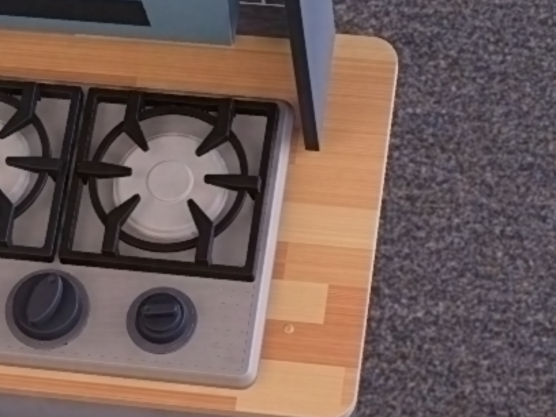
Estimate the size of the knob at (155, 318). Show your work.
True size: about 3.6 cm
Opposite edges: (135, 318), (187, 318)
Size in the image = 187 - 135 = 52 px
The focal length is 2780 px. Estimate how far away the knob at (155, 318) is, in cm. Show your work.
Depth = focal length * true size / size in the image = 2780 * 3.6 / 52 = 192.5 cm
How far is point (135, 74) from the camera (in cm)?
199.0
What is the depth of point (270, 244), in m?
1.907
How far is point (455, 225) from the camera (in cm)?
248.8
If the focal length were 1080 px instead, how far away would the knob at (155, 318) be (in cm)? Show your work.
Depth = focal length * true size / size in the image = 1080 * 3.6 / 52 = 74.8 cm
